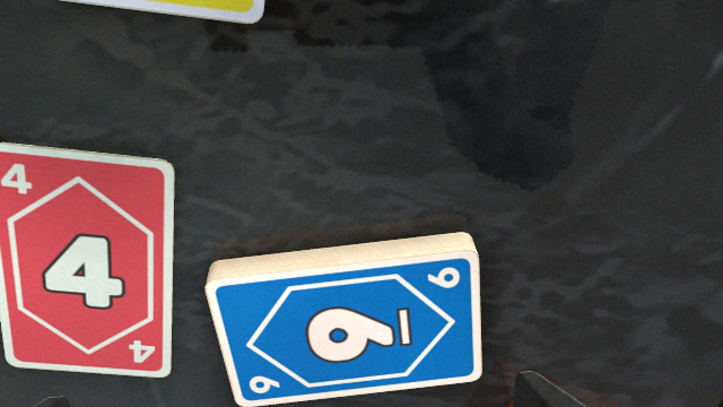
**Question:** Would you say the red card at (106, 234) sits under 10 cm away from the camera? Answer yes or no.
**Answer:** no

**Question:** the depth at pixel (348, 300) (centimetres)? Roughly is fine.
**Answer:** ~22 cm

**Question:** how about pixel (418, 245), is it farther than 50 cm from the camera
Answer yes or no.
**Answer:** no

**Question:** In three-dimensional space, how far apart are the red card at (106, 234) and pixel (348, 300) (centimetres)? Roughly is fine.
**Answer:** ~8 cm

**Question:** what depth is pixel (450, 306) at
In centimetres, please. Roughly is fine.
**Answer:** ~23 cm

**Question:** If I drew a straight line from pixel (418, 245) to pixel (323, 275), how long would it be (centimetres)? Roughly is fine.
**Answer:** ~3 cm

